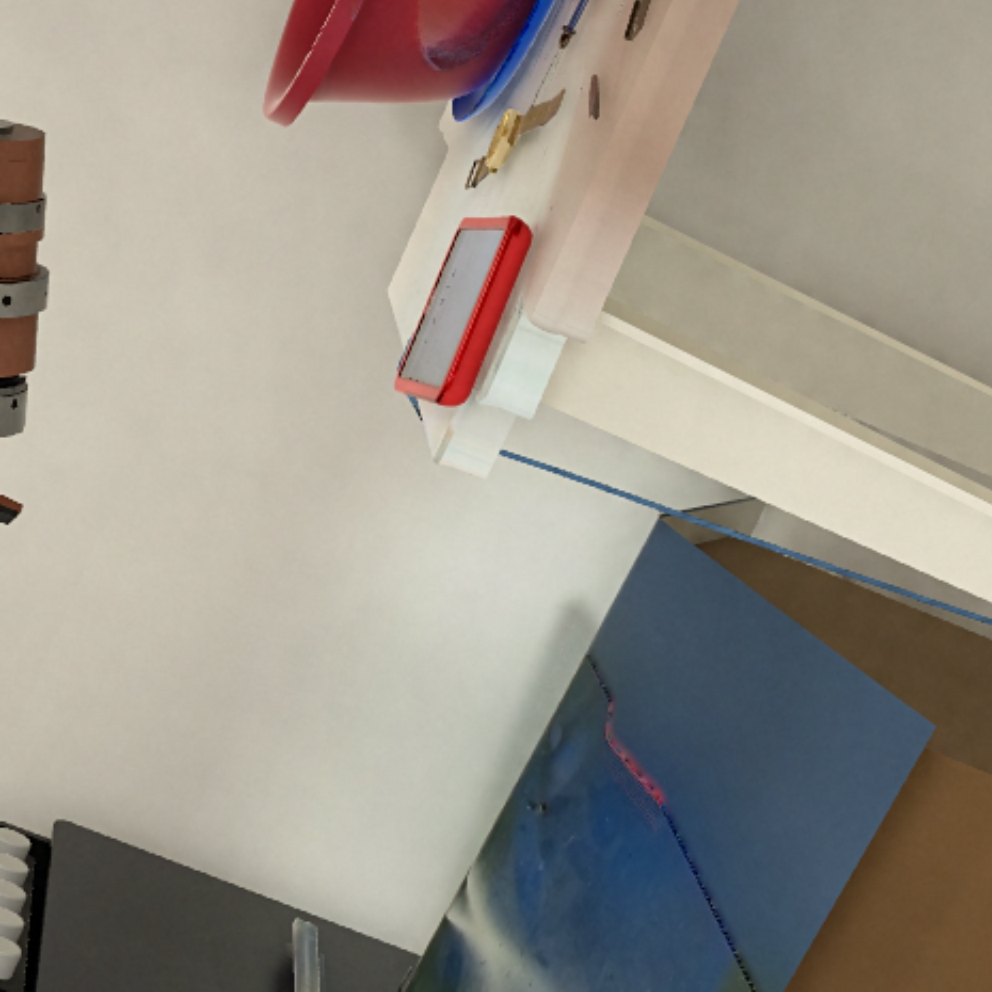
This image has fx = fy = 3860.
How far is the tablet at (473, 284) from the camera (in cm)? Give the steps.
Actual size ≈ 11.1 cm
Edge pixels: (427, 400), (502, 215)
Size in pixels = √((502 - 427)² + (400 - 215)²) = 200 px
Depth = focal length × actual size / size in pixels = 3860 × 11.1 / 200 = 214.2 cm
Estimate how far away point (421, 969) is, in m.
2.521
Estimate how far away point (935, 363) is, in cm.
270.1
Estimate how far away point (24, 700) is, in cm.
275.9
